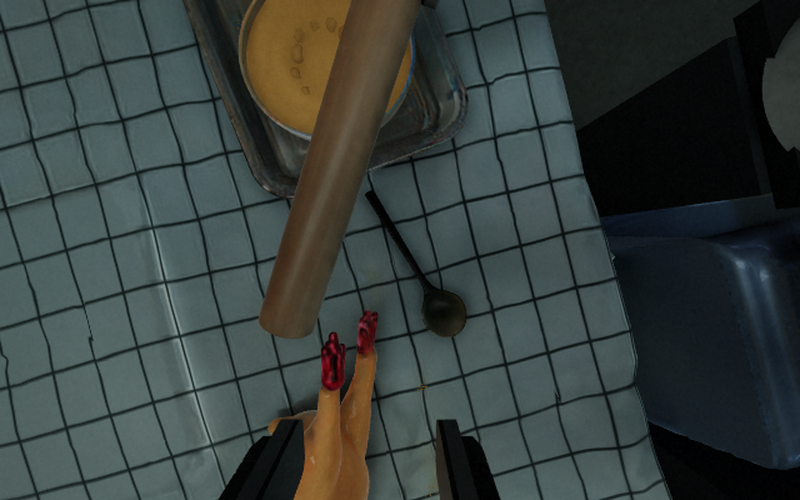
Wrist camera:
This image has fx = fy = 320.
1. How far do I need to slide sideways to line up with the wooden rolling pin at pixel [333, 180]? Answer in centimetres.
Looks like 1.7cm left.
2. How far above or below the gripper's pointing line is the wooden rolling pin at pixel [333, 180] in the wrist camera image? Answer in centimetres.
I'd say 9.4cm up.
3. Horizontal and vertical move so the jaws point at the point at [3, 241]? Answer in centimetres.
Roughly 31.3cm left and 5.2cm up.
4. The point at [94, 345] and the dark spoon at pixel [445, 309], which one is more close to the robot fingers?
closer: the dark spoon at pixel [445, 309]
5. how far left-right is the point at [71, 410] relative to the hand
Answer in centimetres.
I'd say 26.0cm left.
6. How far in front of the tool tip does the wooden rolling pin at pixel [333, 180] sit along the tool axis, ignoring sideways offset? Answer in centimetres.
Around 3.7cm forward.
